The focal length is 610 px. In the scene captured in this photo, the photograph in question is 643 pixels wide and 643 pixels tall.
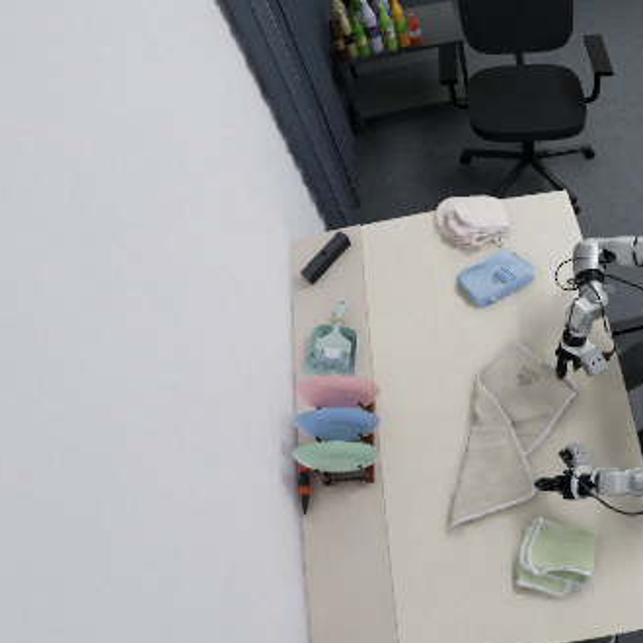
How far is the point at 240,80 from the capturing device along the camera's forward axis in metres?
1.647

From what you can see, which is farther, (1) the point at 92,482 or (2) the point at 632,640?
(2) the point at 632,640

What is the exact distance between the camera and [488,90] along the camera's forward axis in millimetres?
2384

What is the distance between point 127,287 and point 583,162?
2.418 m

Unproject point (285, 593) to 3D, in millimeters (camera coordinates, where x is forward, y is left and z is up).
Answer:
(1205, 88, -571)

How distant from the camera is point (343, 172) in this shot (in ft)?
8.677

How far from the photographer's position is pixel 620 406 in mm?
1292

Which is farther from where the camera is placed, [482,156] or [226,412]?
[482,156]

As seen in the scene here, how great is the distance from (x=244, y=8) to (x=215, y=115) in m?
0.439

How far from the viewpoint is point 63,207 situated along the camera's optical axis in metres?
0.771

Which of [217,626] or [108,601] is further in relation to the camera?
[217,626]

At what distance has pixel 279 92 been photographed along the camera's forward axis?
185.2cm

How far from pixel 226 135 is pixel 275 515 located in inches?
35.79

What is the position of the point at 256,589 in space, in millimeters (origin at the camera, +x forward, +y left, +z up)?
(1075, 134, -501)

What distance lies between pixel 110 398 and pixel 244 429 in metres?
0.463

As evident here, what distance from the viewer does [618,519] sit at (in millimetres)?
1165

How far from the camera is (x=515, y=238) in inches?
63.45
